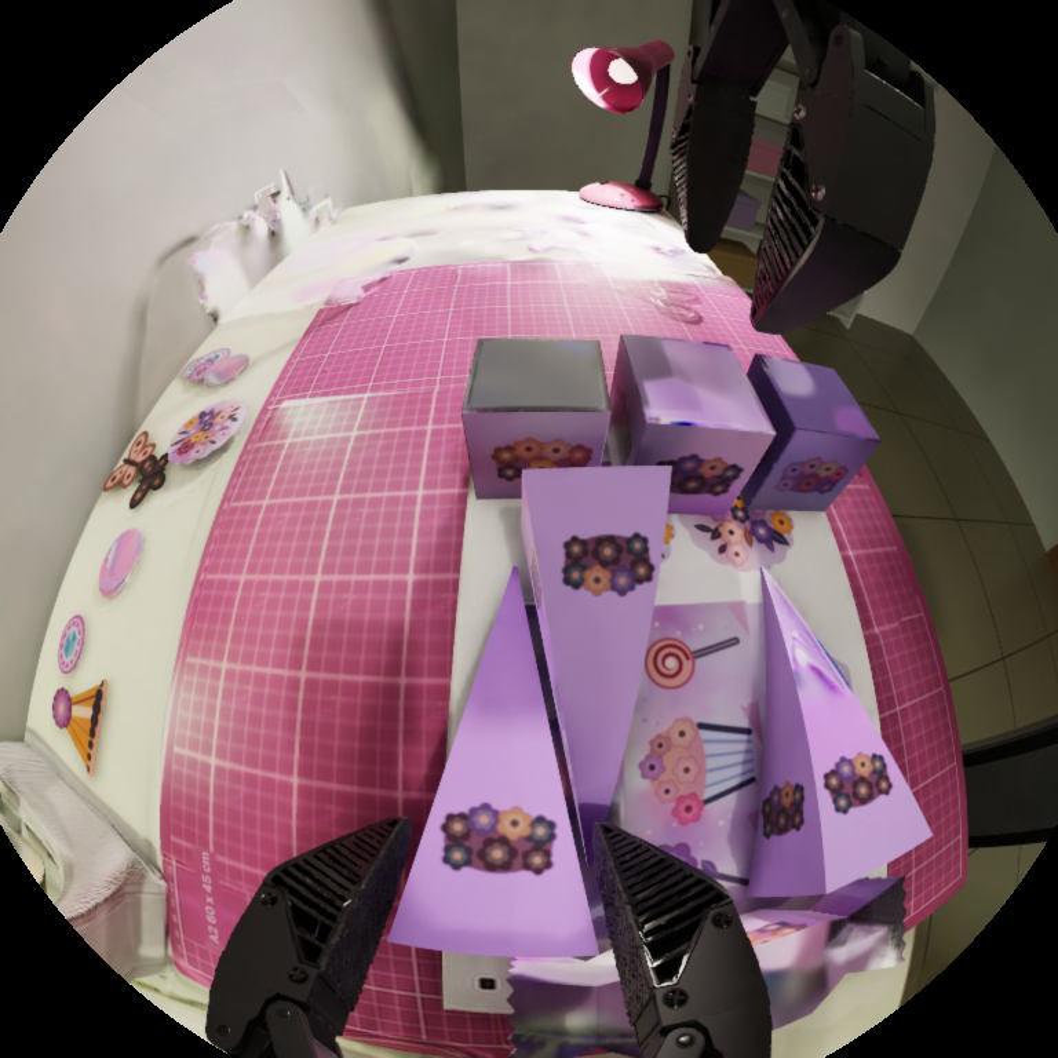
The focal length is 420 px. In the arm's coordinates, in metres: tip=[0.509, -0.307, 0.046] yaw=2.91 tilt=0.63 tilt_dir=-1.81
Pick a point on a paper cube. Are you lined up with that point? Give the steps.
Paper cube: pixel (548, 391)
Going straight down, the gripper lands at: (504, 814)
Gap right in the picture ~ 0.018 m
Gap up in the picture ~ 0.158 m
Picture right, in the arm's axes = (cos(yaw), sin(yaw)) = (cos(2.91), sin(2.91)) = (-0.973, 0.230)
Picture up, in the arm's axes = (-sin(yaw), cos(yaw)) = (-0.230, -0.973)
Move = gap right * picture right + gap up * picture up = 0.018 * (-0.973, 0.230) + 0.158 * (-0.230, -0.973) = (-0.054, -0.150) m
Target = tip + move = (0.509, -0.307) + (-0.054, -0.150) = (0.455, -0.457) m
Distance to move = sqrt((-0.054)**2 + (-0.150)**2) = 0.159 m
Lined up (within 0.02 m)? 0.159 >= 0.02, so no
